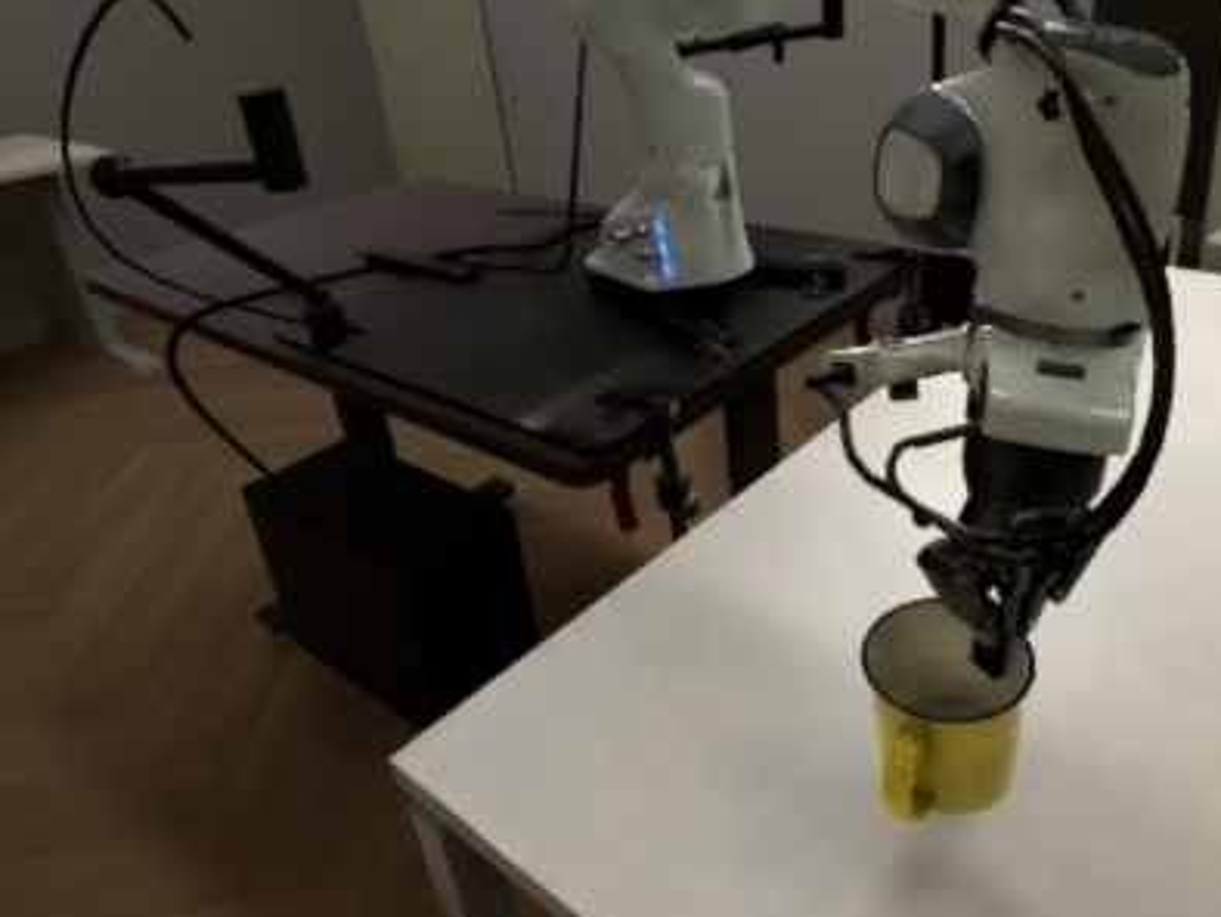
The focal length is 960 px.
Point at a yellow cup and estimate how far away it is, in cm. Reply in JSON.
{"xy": [943, 695], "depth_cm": 61.1}
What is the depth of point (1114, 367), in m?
0.445
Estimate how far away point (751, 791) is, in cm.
62.8
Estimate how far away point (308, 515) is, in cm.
161.7
